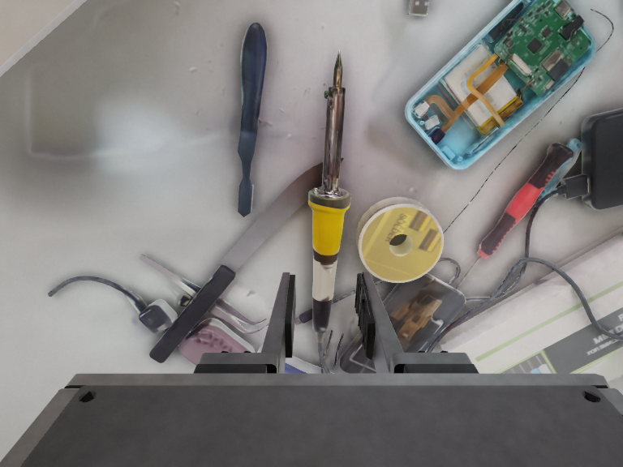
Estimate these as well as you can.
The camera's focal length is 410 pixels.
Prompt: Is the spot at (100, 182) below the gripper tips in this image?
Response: No.

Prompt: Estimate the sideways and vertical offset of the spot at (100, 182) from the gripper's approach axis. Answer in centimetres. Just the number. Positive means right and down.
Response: (-17.0, -3.4)

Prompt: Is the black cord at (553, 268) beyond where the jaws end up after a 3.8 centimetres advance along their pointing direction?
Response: Yes.

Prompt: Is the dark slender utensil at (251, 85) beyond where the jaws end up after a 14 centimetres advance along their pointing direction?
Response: No.

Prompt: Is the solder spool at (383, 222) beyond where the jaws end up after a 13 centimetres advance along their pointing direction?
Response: No.

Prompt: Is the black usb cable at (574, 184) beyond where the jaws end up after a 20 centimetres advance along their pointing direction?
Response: No.

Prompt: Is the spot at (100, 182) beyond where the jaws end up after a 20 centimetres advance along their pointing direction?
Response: No.

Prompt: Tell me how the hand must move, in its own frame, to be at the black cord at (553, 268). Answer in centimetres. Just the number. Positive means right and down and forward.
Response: (18.2, 3.1, 9.2)

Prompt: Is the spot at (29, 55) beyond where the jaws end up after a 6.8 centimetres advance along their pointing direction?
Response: Yes.

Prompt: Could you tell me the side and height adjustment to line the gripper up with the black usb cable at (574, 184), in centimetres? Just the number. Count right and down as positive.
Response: (18.7, -3.6)

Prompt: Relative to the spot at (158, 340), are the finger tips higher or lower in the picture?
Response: Higher.

